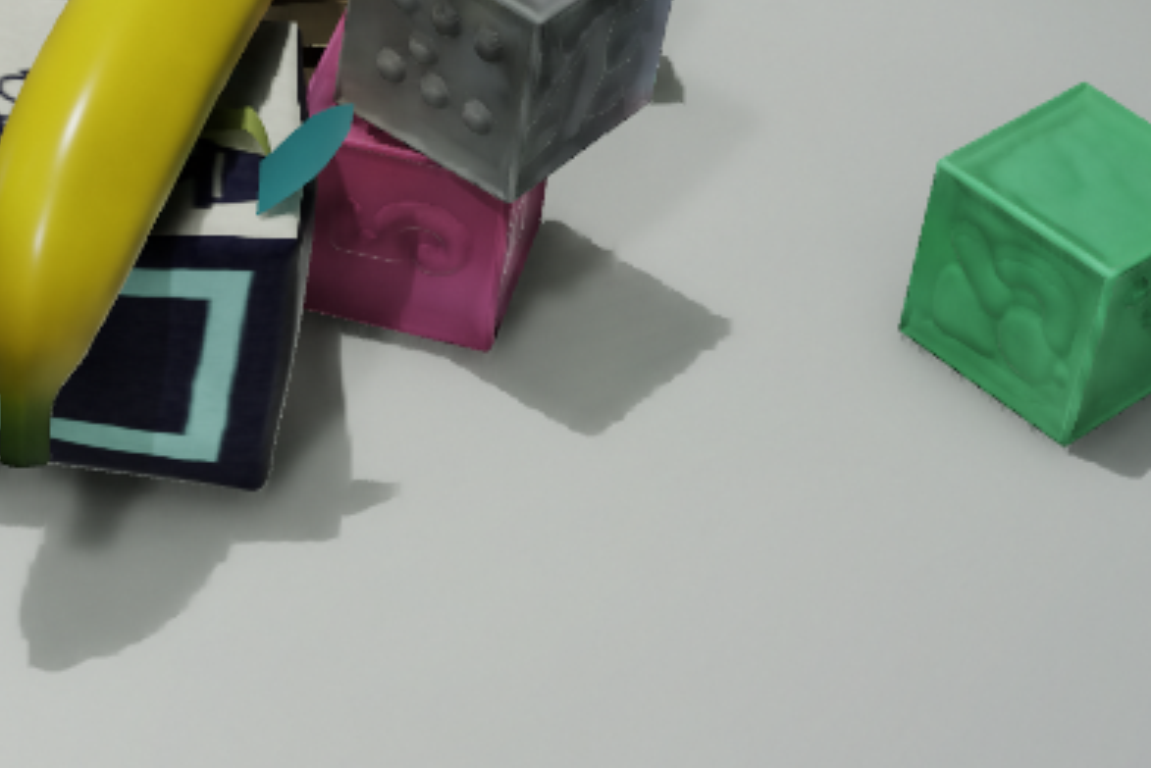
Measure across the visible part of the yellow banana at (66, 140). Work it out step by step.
Physical size ≈ 3.8 cm
Edges: (8, 112), (170, 190)
Size in pixels = sqrt((170 - 8)^2 + (190 - 112)^2) = 180 px
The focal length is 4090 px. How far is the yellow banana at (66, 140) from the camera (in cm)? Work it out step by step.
Depth = focal length * physical size / size in pixels = 4090 * 3.8 / 180 = 86.3 cm
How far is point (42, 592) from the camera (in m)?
0.911
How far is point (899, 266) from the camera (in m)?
1.016
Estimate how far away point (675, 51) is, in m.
1.073
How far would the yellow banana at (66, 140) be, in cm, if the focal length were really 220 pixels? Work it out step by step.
Depth = focal length * physical size / size in pixels = 220 * 3.8 / 180 = 4.6 cm
